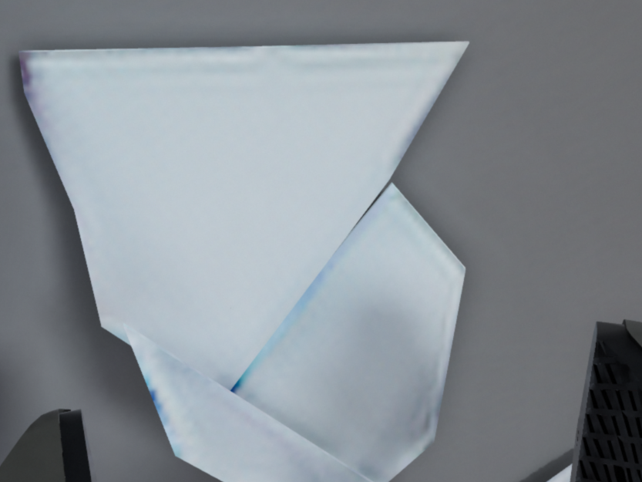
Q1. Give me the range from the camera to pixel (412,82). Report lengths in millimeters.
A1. 143 mm or so.

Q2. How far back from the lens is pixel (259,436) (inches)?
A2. The camera is 5.5 in from pixel (259,436).

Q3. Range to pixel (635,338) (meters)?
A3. That's 0.097 m.

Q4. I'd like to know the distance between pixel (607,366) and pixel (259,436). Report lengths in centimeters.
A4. roughly 5.4 cm

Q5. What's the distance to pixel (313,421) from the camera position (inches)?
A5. 6.0 in.

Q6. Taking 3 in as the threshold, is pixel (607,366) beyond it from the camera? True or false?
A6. true

